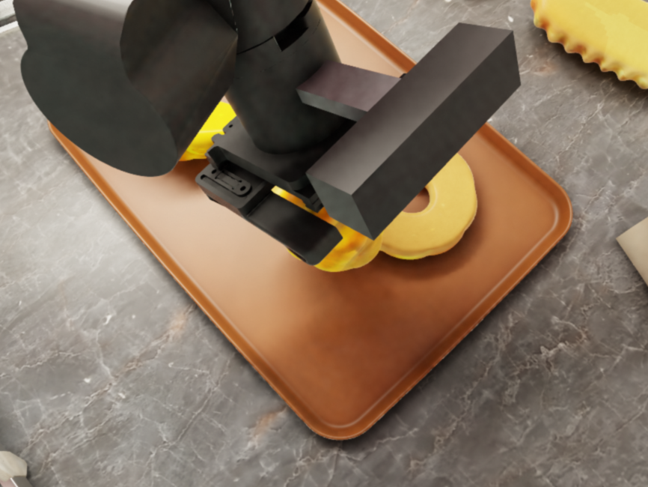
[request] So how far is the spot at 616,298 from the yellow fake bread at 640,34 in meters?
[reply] 0.216 metres.
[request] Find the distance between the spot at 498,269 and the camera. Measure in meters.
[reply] 0.432 metres.
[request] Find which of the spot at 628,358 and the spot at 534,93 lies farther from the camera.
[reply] The spot at 534,93.
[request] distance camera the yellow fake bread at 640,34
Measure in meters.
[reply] 0.464 metres.
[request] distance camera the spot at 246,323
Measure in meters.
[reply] 0.421 metres.
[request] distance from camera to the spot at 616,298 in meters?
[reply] 0.426 metres.
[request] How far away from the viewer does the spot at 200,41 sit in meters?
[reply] 0.185 metres.
